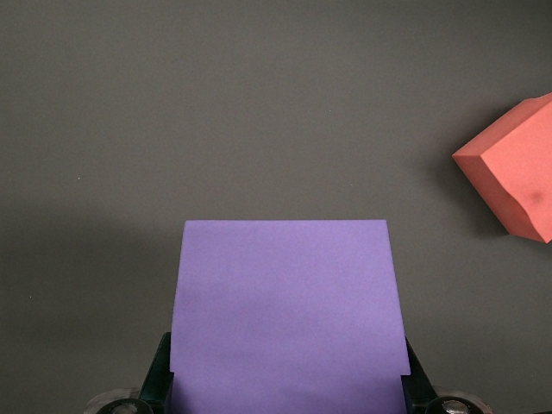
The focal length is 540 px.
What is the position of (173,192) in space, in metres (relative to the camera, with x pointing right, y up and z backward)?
(-0.066, 0.009, -0.351)

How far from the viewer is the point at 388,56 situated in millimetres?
345

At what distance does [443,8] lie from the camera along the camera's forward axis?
343mm

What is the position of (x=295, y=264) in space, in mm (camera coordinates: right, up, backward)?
(5, -16, -152)

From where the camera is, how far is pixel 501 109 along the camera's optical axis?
34.7 cm

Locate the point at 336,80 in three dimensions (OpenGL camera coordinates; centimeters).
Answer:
(3.9, 8.1, -34.6)

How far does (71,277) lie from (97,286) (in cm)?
1.8

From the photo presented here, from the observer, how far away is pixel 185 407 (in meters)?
0.13

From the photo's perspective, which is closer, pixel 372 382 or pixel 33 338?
pixel 372 382

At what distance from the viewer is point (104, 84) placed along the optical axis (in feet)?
1.14

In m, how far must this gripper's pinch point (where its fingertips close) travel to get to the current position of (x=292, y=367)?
0.03

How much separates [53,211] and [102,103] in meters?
0.08

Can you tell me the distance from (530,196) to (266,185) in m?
0.16

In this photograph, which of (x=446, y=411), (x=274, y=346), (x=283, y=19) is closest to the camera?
(x=446, y=411)

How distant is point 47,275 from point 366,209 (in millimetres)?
214

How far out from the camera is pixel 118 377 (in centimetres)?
36.0

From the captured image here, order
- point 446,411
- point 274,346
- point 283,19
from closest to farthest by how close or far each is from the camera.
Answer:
point 446,411 < point 274,346 < point 283,19

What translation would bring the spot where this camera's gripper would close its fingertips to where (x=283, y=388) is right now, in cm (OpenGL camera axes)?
(-0.2, 0.3, 3.3)

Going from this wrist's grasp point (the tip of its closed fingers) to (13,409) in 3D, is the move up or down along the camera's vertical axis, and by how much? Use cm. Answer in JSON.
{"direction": "down", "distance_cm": 8.8}

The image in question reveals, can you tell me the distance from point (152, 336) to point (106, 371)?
0.04 meters

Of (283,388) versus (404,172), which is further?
(404,172)

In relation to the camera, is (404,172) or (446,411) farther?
(404,172)

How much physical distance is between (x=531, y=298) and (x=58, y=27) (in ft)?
1.16

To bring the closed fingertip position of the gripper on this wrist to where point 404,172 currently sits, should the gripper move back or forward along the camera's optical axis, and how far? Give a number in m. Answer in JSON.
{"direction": "forward", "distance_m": 0.186}

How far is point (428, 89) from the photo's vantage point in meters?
0.35

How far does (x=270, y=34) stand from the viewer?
344mm

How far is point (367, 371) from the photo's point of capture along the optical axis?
13.4cm
